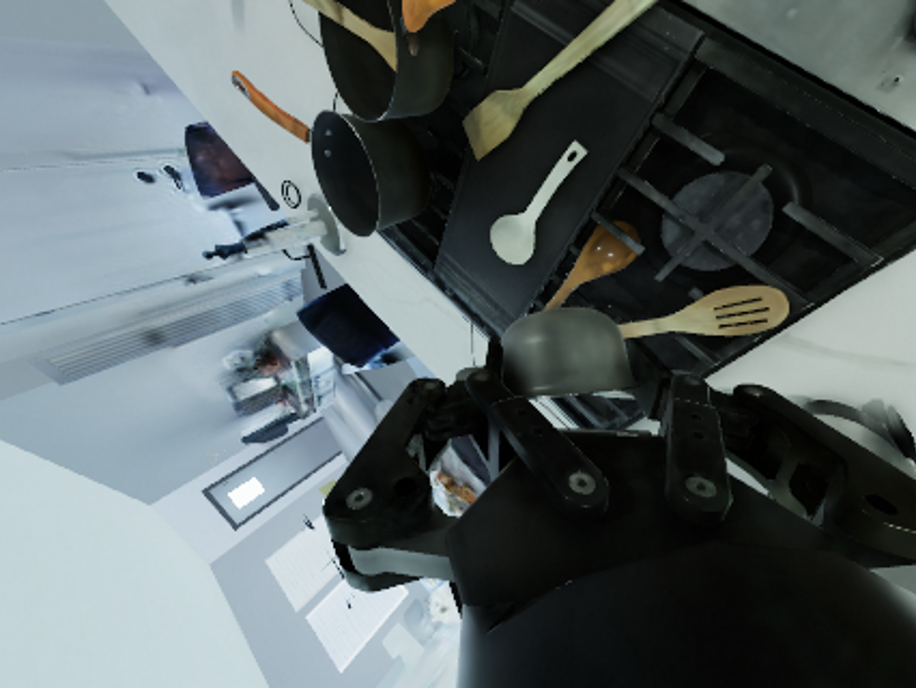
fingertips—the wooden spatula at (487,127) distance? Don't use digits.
Four hundred forty-nine millimetres

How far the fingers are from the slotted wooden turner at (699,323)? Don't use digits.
Three hundred thirty-nine millimetres

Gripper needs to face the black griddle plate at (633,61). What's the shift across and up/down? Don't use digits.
One hundred seven millimetres right, two hundred four millimetres up

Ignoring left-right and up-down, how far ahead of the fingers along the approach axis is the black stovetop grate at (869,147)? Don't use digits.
One hundred seventy-three millimetres

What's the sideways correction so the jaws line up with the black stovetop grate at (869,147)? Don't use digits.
Two hundred seventy-six millimetres right

